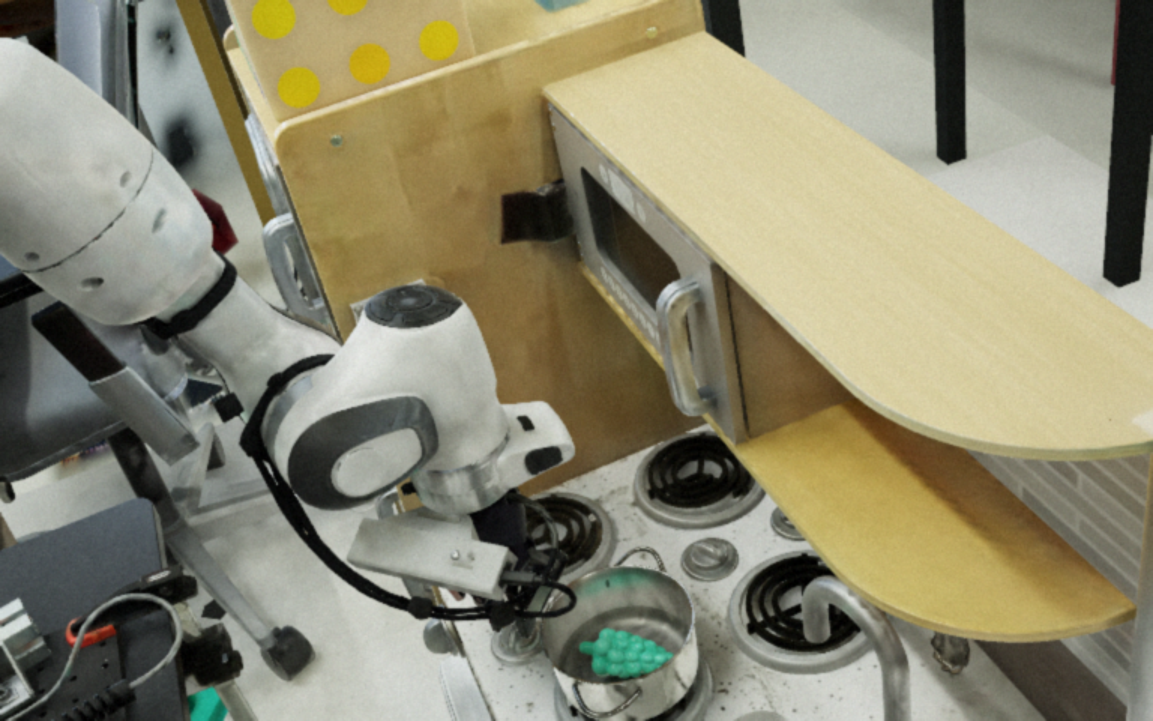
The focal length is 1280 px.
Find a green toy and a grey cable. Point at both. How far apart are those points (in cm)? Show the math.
Green toy: pixel (619, 660), depth ≈ 105.0 cm
Grey cable: pixel (176, 619), depth ≈ 101.8 cm
Gap in the image plane ≈ 35.5 cm
Depth gap = 105.0 - 101.8 = 3.2 cm
Distance = sqrt(gap in the image plane^2 + depth gap^2) = sqrt(35.5^2 + 3.2^2) = 35.6 cm
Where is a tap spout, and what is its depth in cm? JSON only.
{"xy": [888, 639], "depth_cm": 85.8}
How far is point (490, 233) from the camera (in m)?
1.139
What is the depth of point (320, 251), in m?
1.088
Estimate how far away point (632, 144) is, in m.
0.970
